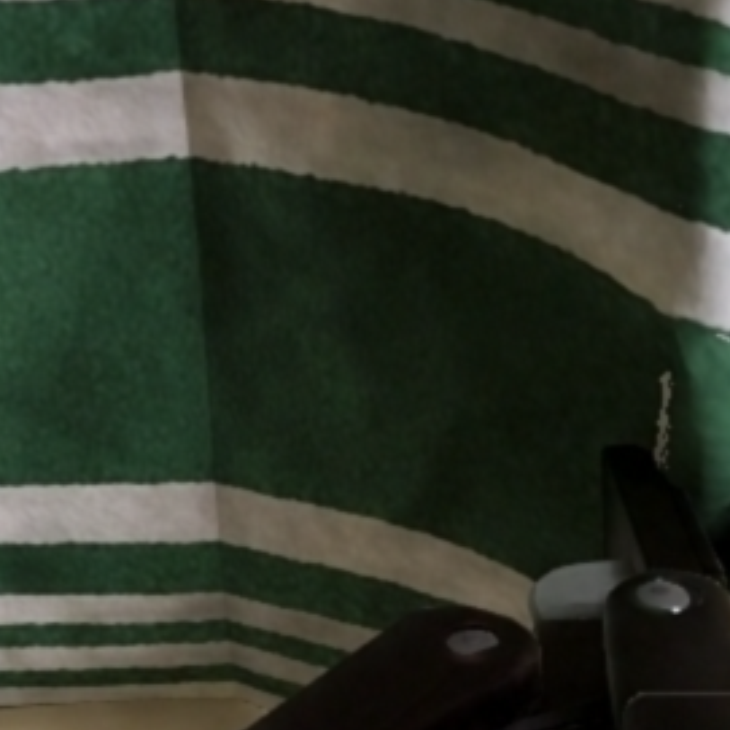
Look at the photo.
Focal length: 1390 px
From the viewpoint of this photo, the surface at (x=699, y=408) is 0.148 m away.
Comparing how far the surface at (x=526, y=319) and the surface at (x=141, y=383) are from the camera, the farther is the surface at (x=141, y=383).
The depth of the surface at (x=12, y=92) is 0.184 m.
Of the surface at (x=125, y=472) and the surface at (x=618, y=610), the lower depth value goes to the surface at (x=618, y=610).
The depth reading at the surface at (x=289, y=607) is 0.228 m.
